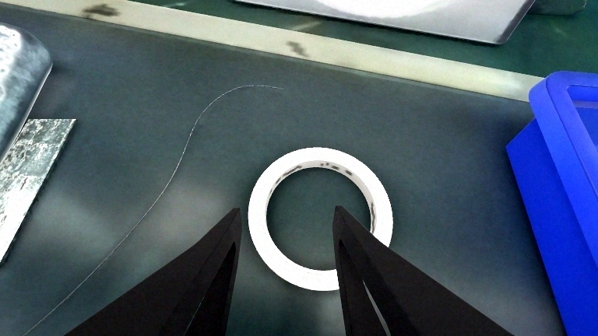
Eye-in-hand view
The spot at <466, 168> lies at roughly 8.0 inches from the camera.
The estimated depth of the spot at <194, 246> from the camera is 3.1 inches.
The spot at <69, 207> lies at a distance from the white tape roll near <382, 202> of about 8.6 inches.
